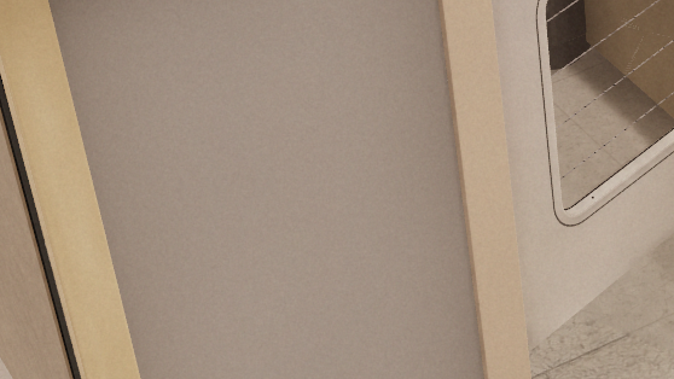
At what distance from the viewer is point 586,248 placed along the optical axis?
4.831 ft

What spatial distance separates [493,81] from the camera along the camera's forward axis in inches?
51.49

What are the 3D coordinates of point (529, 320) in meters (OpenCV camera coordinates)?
(0.120, 0.082, 1.457)

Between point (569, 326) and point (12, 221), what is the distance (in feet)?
1.83

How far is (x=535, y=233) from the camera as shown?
142.6 cm

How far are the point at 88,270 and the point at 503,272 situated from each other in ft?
0.89

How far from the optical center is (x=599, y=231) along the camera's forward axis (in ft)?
4.84

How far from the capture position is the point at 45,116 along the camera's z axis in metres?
1.19

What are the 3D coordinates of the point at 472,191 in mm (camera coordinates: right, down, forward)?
(78, 1, 1345)

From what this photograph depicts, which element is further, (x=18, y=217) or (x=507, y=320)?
(x=507, y=320)

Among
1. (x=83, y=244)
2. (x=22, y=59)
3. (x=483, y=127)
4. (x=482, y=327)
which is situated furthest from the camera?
(x=482, y=327)

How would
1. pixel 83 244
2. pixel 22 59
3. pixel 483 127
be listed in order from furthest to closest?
pixel 483 127
pixel 83 244
pixel 22 59

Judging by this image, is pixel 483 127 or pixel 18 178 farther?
pixel 483 127

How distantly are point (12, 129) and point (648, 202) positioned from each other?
0.48 m

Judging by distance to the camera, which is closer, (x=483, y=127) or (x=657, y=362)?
(x=483, y=127)

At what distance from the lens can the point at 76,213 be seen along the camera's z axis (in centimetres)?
122.6

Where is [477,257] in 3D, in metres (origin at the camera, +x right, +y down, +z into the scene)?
(0.083, 0.040, 1.375)

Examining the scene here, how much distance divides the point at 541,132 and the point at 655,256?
0.40m

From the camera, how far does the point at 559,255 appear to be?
1.45m

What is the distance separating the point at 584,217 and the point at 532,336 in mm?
81

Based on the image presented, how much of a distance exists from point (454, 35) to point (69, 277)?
24.7 cm

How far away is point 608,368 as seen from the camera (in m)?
1.67

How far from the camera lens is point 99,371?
1290mm
